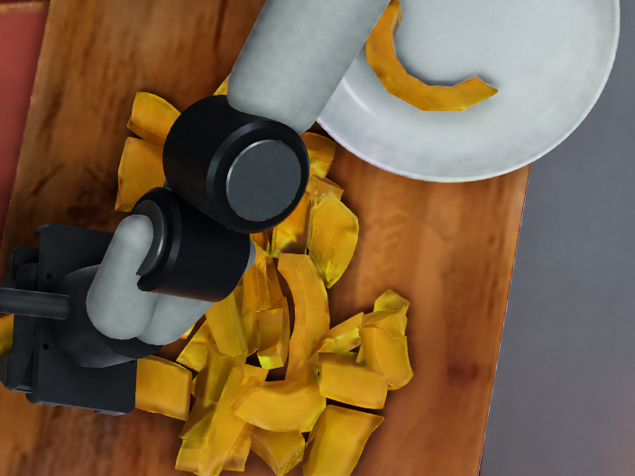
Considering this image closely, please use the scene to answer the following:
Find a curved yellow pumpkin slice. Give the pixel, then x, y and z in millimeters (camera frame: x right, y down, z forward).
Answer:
[427, 99], at (65, -82, 2694)

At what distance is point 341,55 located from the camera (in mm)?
2463

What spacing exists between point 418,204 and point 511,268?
6.7 centimetres

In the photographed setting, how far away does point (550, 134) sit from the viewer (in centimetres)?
269.1

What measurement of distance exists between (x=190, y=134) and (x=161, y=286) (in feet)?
0.282

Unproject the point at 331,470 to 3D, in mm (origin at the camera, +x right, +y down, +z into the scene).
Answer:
(8, 135, 2656)

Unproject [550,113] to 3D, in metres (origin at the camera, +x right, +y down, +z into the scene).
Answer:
(0.138, -0.074, 2.703)

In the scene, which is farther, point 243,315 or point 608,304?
point 608,304

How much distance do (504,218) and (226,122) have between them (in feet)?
0.971

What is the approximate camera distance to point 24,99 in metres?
2.745

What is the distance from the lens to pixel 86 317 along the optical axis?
8.327 ft

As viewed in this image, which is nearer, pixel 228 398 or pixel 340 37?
pixel 340 37

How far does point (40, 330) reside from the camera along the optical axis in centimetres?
256.7

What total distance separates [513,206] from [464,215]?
1.15 inches

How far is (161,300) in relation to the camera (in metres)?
2.530

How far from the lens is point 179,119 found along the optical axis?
97.77 inches

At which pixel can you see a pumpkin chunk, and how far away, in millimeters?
(207,443), 2654 millimeters

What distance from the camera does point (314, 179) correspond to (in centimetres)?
269.0

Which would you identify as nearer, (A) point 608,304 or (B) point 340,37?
(B) point 340,37
